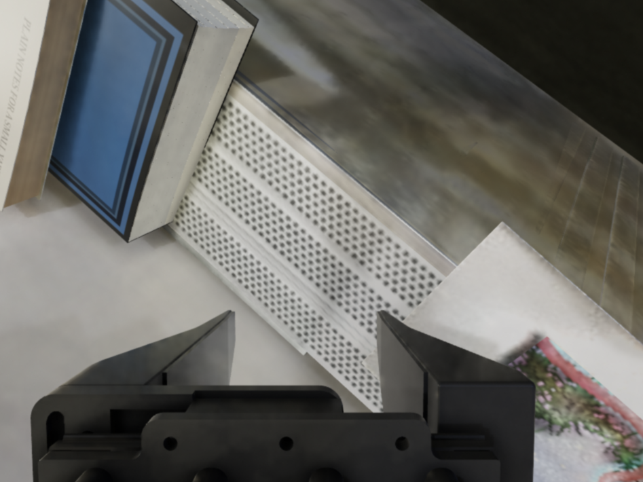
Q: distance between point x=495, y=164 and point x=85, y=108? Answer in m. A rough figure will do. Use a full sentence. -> The actual distance between point x=495, y=164 and point x=85, y=108 is close to 0.26 m.
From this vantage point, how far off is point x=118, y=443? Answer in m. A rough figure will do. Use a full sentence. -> In camera coordinates, point x=118, y=443 has a depth of 0.10 m.
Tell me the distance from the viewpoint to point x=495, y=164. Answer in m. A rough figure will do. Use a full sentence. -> The range from the camera to point x=495, y=164 is 0.37 m.
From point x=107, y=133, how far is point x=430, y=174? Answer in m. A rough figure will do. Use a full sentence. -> Point x=107, y=133 and point x=430, y=174 are 0.18 m apart.
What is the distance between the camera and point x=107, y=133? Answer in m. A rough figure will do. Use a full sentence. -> The depth of point x=107, y=133 is 0.27 m.
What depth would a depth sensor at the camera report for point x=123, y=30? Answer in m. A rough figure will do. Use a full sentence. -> From the viewpoint of this photo, point x=123, y=30 is 0.23 m away.
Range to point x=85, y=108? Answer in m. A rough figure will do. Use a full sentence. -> The distance between the camera and point x=85, y=108 comes out to 0.27 m.
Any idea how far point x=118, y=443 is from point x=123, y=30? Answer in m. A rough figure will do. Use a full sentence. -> Measured point to point, point x=118, y=443 and point x=123, y=30 are 0.20 m apart.
